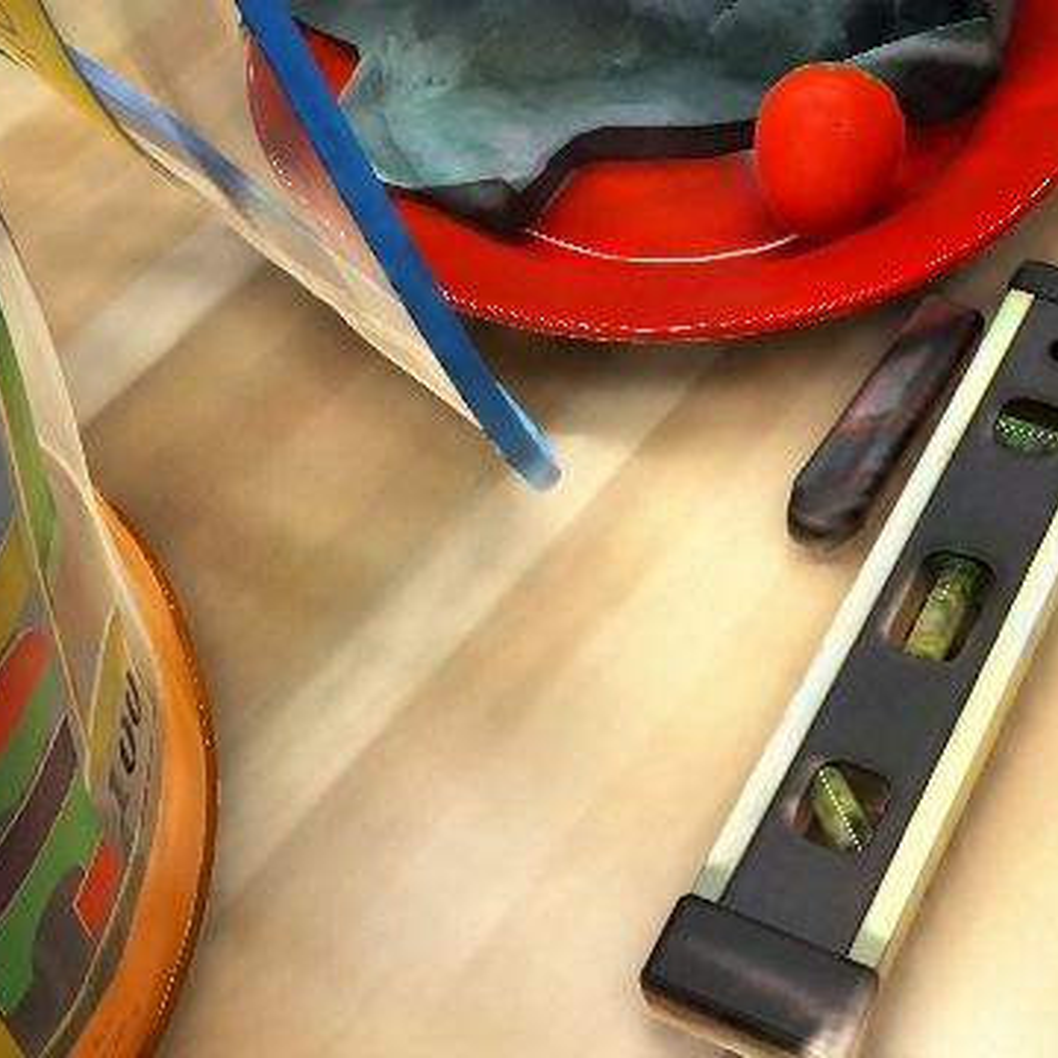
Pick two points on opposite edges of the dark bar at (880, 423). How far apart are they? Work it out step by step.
Actual size ≈ 2.0 cm
Edge pixels: (849, 403), (916, 445)
Size in the image = √((916 − 849)² + (445 − 403)²) = 79 px
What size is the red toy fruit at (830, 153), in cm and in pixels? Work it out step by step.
Actual size ≈ 4.7 cm
Edge pixels: (830, 62), (830, 238)
Size in the image = 238 − 62 = 176 px
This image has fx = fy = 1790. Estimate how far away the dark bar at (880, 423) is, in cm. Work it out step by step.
Distance from the camera = focal length × actual size ÷ size in the image = 1790 × 2.0 ÷ 79 = 45.3 cm
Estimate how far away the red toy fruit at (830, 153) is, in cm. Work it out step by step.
Distance from the camera = focal length × actual size ÷ size in the image = 1790 × 4.7 ÷ 176 = 47.8 cm
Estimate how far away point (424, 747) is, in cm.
41.9
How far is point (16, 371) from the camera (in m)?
0.274
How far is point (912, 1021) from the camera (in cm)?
37.3
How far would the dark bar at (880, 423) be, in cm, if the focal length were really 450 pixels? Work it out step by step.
Distance from the camera = focal length × actual size ÷ size in the image = 450 × 2.0 ÷ 79 = 11.4 cm
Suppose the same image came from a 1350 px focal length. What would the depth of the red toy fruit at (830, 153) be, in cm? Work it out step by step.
Distance from the camera = focal length × actual size ÷ size in the image = 1350 × 4.7 ÷ 176 = 36.1 cm
